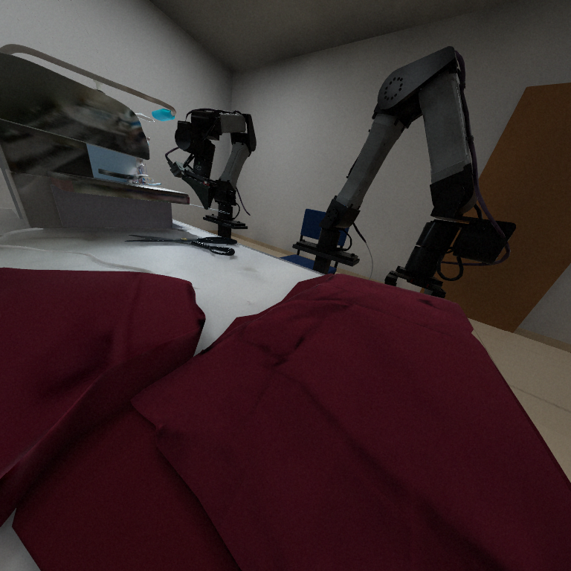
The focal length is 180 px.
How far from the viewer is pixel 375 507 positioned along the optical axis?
6.7 centimetres

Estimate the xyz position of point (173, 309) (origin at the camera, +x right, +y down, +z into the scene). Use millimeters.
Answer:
(-89, 19, 146)

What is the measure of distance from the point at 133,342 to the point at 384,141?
0.57 m

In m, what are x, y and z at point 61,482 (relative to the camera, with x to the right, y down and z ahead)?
(-0.084, 0.074, 0.069)

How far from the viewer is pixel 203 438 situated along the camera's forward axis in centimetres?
8.3

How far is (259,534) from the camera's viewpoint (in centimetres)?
6.0

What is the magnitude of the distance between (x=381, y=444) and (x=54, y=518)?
12.6 cm

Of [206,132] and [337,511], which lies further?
[206,132]

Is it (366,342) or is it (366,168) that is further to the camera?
(366,168)

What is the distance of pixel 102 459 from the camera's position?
76 millimetres

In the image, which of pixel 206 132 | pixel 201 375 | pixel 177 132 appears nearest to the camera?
pixel 201 375

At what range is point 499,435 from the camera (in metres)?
0.10

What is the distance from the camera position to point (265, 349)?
0.14m

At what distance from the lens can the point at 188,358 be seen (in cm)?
12.7

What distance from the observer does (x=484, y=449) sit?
0.09 meters

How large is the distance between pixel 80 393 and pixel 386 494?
136 mm

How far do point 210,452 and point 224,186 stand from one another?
0.84 metres

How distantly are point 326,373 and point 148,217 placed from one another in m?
0.53

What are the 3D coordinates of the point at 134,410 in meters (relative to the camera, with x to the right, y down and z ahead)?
(-0.078, 0.064, 0.095)

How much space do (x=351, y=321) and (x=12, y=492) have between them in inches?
8.23

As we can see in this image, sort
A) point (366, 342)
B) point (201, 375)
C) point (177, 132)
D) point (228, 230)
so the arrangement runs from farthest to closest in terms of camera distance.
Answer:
point (228, 230) → point (177, 132) → point (366, 342) → point (201, 375)

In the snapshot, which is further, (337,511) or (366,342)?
(366,342)

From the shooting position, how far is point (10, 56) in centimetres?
26.0
